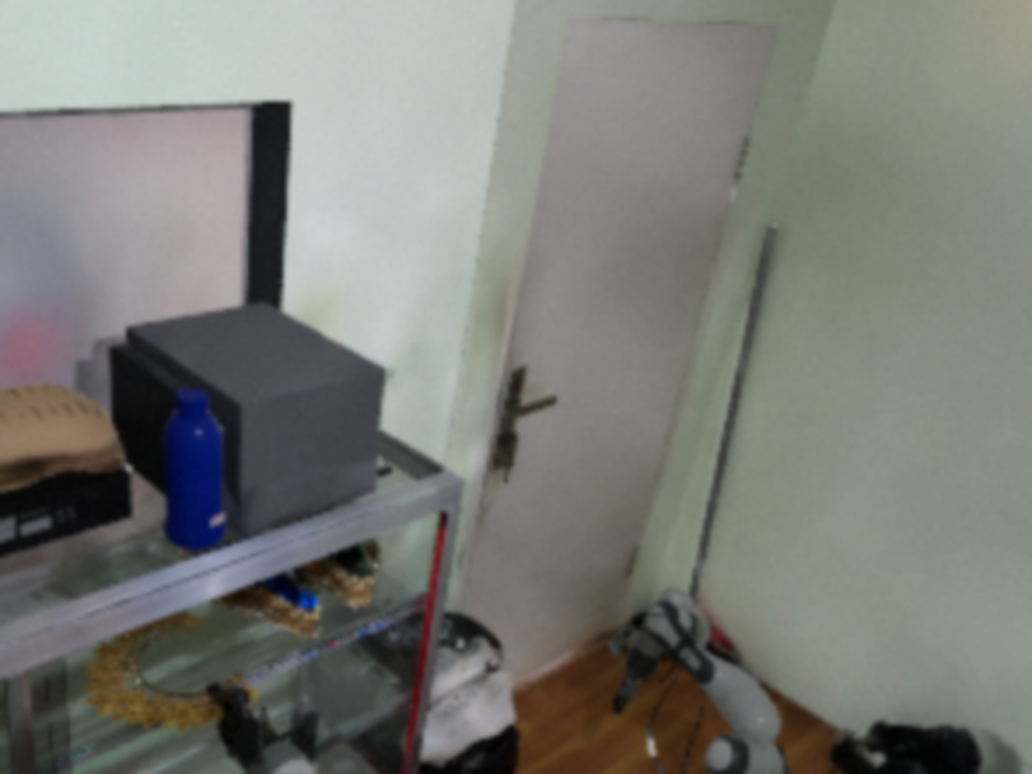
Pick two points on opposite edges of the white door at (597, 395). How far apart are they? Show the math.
Actual size ≈ 200.8 cm
Endpoints: (542, 675), (672, 21)
Apparent size = √((672 − 542)² + (675 − 21)²) = 667 px
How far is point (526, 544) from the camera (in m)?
3.02
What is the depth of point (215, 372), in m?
1.62
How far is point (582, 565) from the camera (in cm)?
331.3
